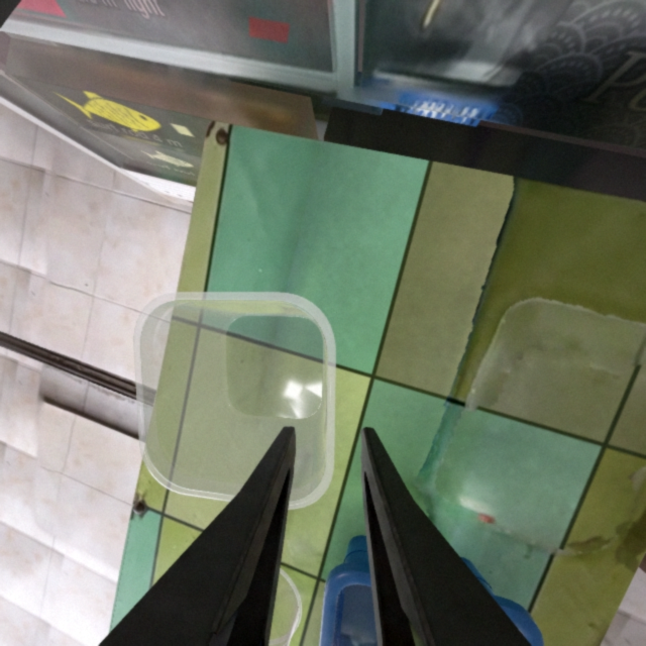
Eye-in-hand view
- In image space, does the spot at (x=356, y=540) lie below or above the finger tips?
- Below
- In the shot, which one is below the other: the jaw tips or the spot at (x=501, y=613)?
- The spot at (x=501, y=613)
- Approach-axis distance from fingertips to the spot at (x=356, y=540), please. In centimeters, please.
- 3.1cm
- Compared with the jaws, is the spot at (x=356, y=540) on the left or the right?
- Right
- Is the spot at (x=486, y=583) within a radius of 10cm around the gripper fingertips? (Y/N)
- N
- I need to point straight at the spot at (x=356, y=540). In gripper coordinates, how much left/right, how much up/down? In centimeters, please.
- Right: 3.0cm, down: 19.9cm
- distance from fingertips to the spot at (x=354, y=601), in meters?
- 0.270m
